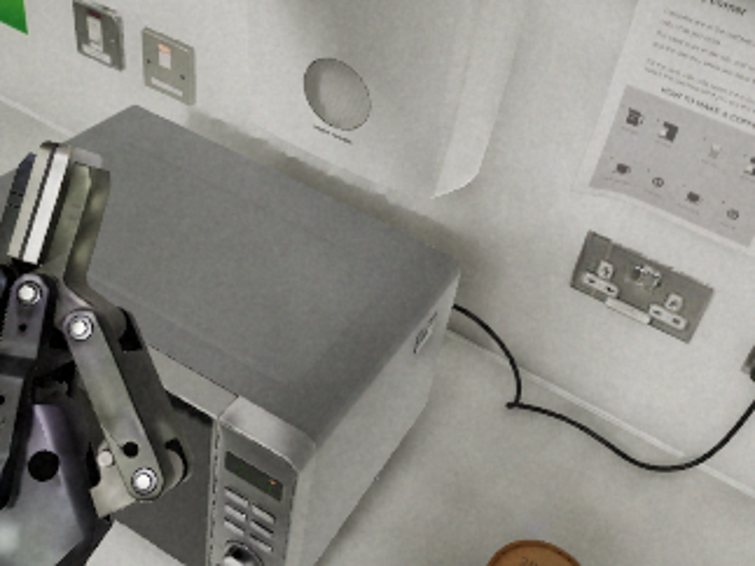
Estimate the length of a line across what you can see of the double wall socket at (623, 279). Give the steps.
True size ≈ 14.7 cm
Edge pixels: (577, 259), (703, 316)
Apparent size = √((703 - 577)² + (316 - 259)²) = 138 px
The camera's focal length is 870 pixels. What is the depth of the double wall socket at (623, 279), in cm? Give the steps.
Distance = focal length · true size / apparent size = 870 · 14.7 / 138 = 92.7 cm
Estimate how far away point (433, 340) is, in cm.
90.1
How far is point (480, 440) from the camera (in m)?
1.011
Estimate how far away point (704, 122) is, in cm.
83.2
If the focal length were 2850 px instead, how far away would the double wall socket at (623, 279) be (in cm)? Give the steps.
Distance = focal length · true size / apparent size = 2850 · 14.7 / 138 = 303.6 cm
